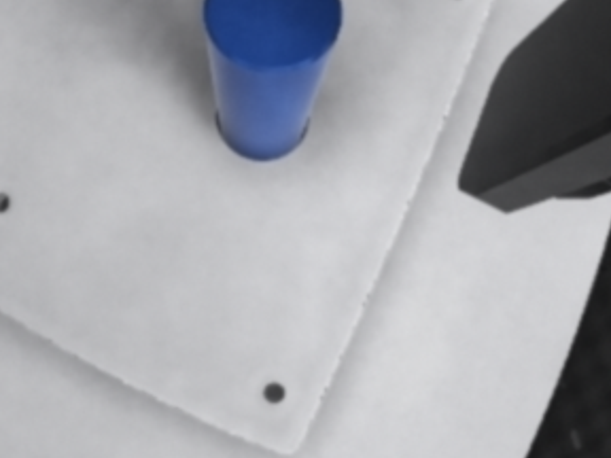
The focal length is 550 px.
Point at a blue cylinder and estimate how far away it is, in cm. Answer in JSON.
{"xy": [268, 104], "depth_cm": 6.9}
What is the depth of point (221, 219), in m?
0.095
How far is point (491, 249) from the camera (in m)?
0.112
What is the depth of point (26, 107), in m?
0.091
